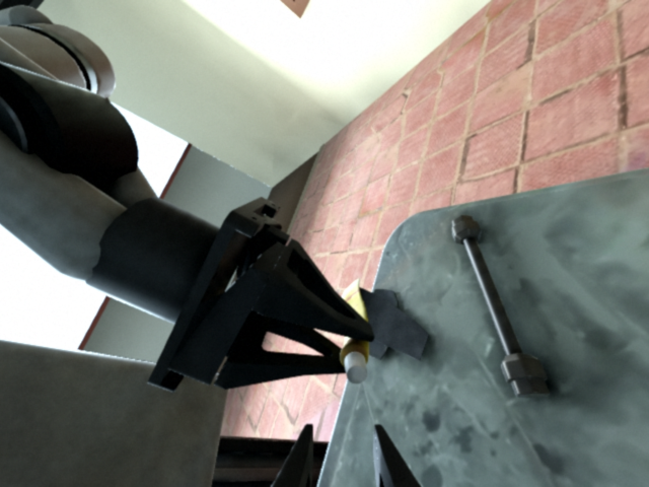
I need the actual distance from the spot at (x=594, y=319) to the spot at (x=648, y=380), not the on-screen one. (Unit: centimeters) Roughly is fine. About 3 cm.
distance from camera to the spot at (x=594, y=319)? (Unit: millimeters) About 130 mm.
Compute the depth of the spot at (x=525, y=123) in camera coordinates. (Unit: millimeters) About 1002 mm.
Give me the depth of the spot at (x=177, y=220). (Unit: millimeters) About 134 mm.
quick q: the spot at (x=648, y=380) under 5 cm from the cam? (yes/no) No.
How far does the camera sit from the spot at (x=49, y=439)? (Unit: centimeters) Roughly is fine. About 24 cm.
